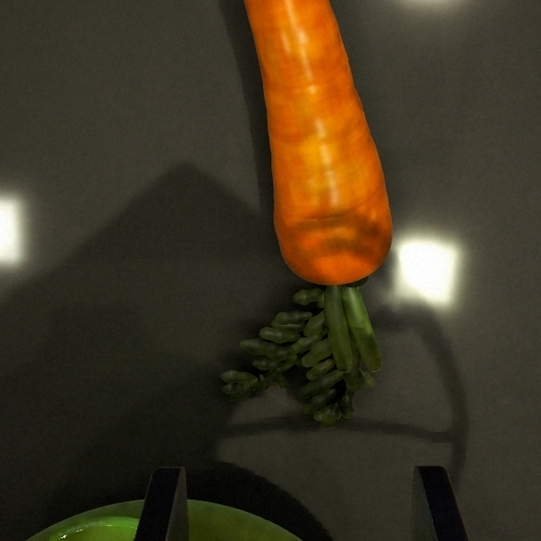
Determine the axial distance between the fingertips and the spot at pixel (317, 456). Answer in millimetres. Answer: 124 mm
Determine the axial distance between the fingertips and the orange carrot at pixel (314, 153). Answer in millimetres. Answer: 79 mm
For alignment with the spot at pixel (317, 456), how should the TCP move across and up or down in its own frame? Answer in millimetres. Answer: 10 mm right / 81 mm down
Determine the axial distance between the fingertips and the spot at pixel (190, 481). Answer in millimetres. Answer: 123 mm
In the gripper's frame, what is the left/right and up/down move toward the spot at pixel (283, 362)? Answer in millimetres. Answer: 5 mm left / 32 mm down
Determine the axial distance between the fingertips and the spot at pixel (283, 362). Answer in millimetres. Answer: 118 mm
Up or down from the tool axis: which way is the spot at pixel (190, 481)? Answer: down
